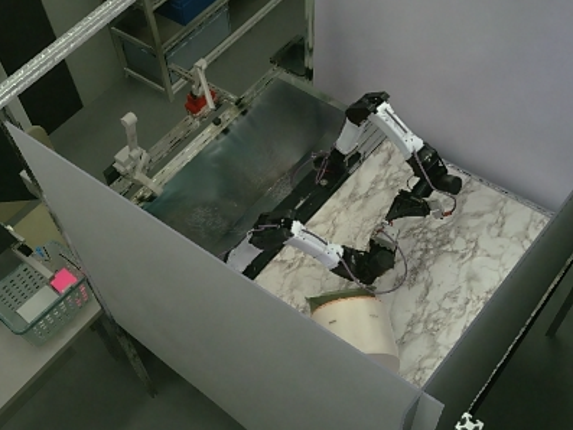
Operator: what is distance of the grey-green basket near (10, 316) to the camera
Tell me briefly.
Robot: Its depth is about 2.22m.
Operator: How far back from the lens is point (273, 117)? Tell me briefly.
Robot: 2.71m, roughly.
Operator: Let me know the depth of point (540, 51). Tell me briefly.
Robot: 2.03m from the camera.
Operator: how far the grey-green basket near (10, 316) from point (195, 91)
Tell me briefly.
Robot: roughly 1.06m
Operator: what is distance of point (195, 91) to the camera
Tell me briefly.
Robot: 2.59m, roughly.
